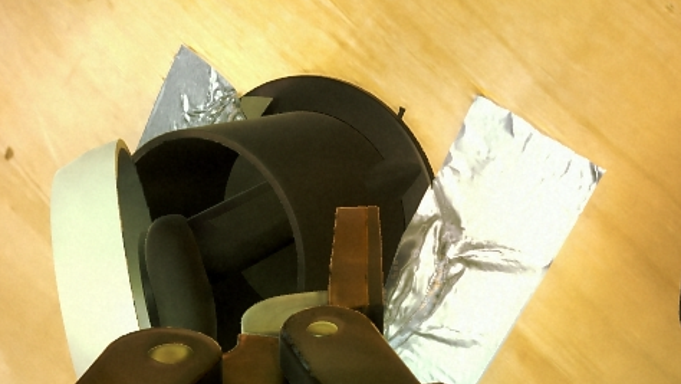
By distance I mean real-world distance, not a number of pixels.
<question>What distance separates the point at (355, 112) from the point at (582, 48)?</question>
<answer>8.2 cm.</answer>
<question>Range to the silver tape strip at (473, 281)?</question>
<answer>34.1 cm.</answer>
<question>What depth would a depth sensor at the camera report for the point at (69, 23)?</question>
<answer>41.8 cm.</answer>
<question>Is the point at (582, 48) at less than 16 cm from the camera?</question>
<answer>No.</answer>
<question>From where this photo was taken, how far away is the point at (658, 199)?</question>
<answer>30.7 cm.</answer>
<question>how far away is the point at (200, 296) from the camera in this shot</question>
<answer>29.7 cm.</answer>
